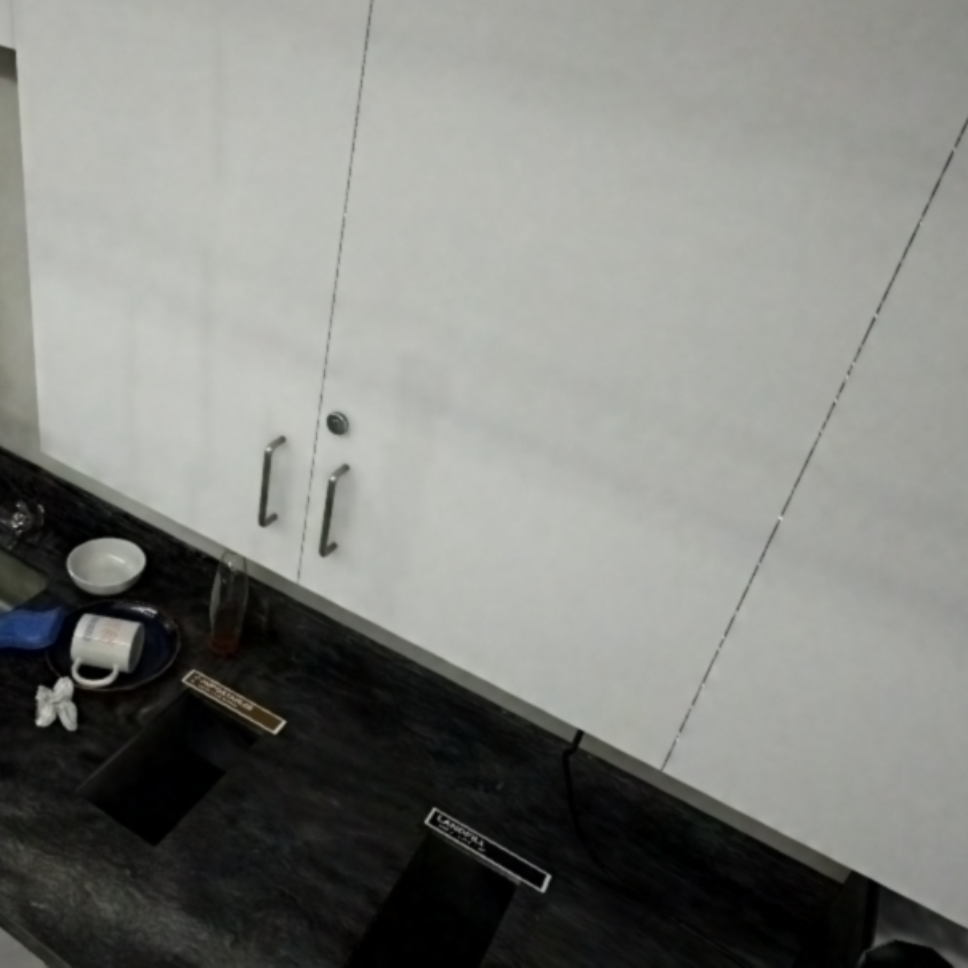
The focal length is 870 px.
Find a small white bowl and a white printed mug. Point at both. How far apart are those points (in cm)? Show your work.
Small white bowl: pixel (92, 569), depth: about 164.0 cm
White printed mug: pixel (104, 638), depth: about 140.0 cm
Gap in the image plane: about 12.6 cm
Depth gap = 164.0 - 140.0 = 24.0 cm
Distance = sqrt(gap in the image plane^2 + depth gap^2) = sqrt(12.6^2 + 24.0^2) = 27.1 cm
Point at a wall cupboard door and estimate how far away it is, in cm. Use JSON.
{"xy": [164, 242], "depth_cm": 90.6}
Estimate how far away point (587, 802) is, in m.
1.34
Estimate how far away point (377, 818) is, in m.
1.28
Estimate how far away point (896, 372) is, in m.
0.61
